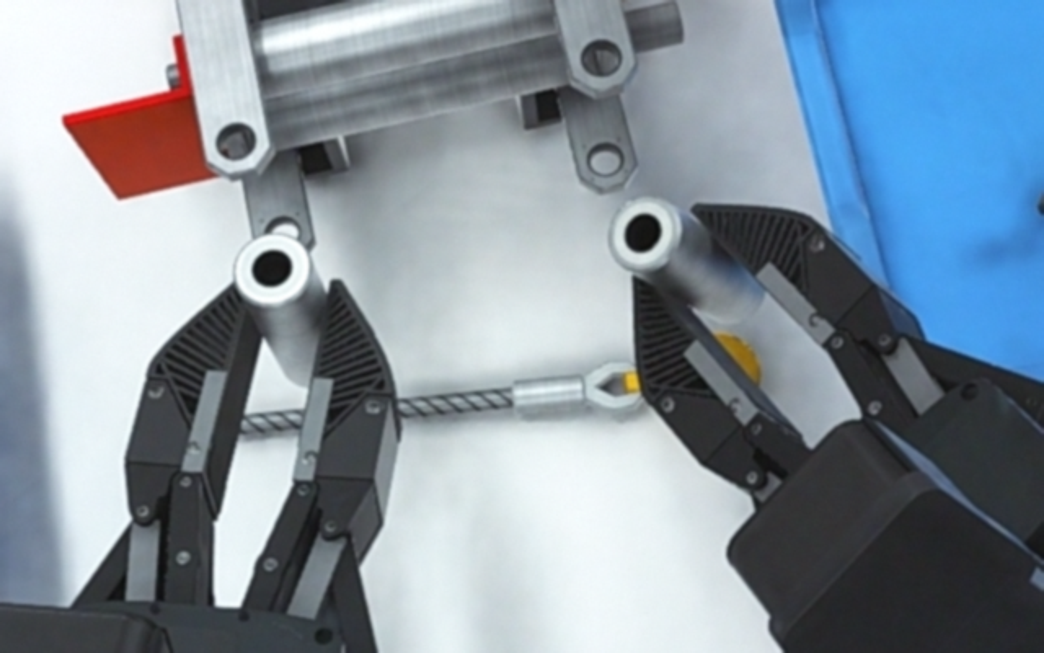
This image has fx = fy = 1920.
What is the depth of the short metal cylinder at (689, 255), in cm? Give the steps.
Actual size ≈ 2.3 cm
Edges: (668, 293), (706, 228)
Apparent size = √((706 − 668)² + (293 − 228)²) = 75 px
Depth = focal length × actual size ÷ apparent size = 1920 × 2.3 ÷ 75 = 58.9 cm
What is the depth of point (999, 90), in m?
0.77
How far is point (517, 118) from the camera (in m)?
0.78
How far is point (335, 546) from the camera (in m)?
0.54
